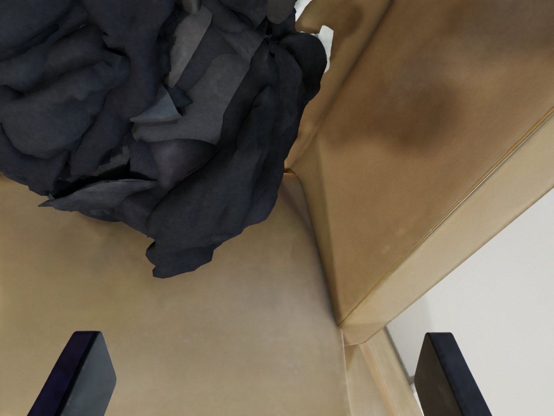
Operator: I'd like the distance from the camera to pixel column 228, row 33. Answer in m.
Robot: 0.311 m
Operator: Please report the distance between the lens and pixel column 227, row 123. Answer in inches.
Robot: 13.9 in
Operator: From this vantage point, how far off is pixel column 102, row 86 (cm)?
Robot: 26.9 cm
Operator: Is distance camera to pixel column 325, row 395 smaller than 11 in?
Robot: no
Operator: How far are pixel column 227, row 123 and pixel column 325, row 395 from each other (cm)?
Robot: 39.7 cm
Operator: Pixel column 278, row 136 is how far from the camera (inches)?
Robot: 15.6 in
